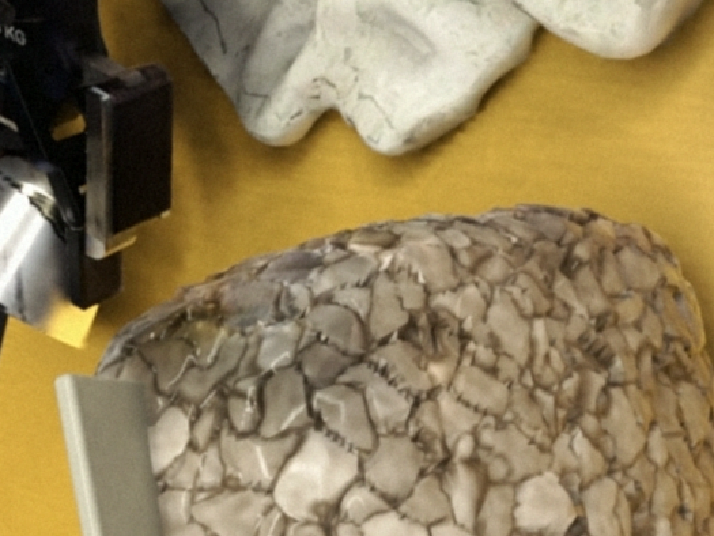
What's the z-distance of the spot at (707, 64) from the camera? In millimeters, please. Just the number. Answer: 572
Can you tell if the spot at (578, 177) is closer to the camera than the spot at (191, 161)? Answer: yes
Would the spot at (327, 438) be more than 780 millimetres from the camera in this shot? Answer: no
